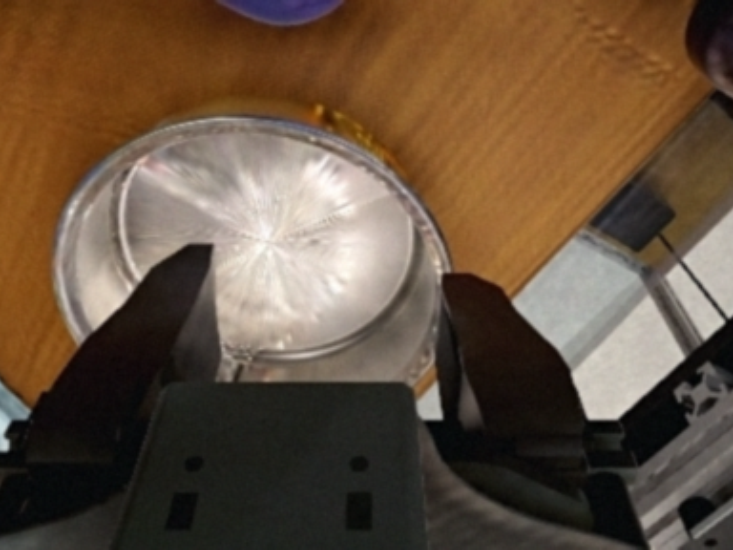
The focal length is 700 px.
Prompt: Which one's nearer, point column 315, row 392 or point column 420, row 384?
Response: point column 315, row 392

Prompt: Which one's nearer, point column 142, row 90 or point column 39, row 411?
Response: point column 39, row 411

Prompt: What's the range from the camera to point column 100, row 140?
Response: 18.2 centimeters

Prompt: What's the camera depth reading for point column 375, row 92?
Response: 17.4 centimeters

